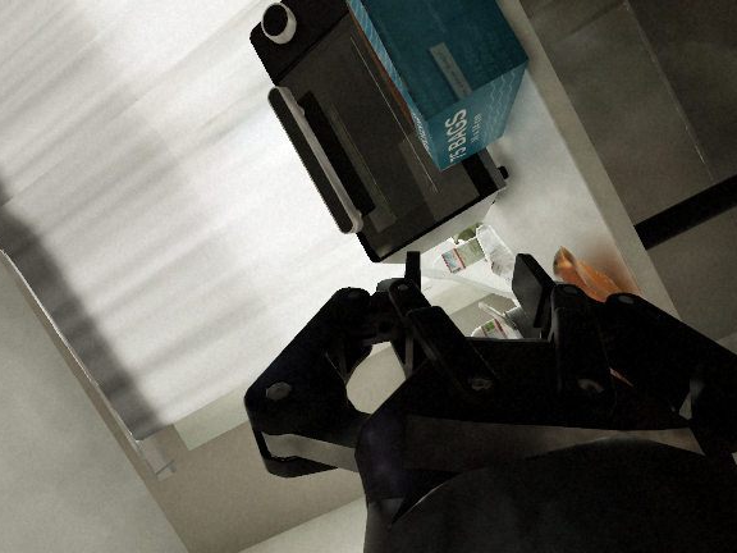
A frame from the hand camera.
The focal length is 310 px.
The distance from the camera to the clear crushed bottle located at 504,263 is fifty-eight centimetres.
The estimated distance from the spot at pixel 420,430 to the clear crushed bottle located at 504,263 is fifty-eight centimetres.
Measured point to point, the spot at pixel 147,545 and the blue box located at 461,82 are one hundred ninety-nine centimetres apart.
